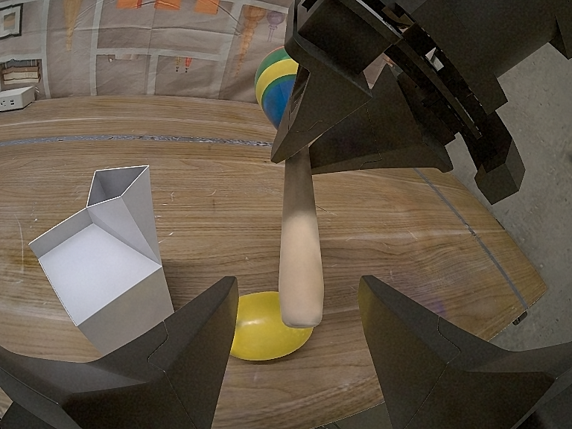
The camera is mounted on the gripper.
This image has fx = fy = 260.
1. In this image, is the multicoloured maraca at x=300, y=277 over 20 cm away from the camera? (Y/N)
N
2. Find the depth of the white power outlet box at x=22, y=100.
39.8 cm
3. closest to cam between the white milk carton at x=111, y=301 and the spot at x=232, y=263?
the white milk carton at x=111, y=301
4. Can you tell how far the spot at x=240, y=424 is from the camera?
15.8 cm
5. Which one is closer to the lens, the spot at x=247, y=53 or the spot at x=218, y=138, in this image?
the spot at x=218, y=138
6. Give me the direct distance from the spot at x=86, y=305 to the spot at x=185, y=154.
33.8 cm
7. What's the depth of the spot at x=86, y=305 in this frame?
12.3 cm
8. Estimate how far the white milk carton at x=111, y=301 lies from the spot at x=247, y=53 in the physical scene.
65.7 cm
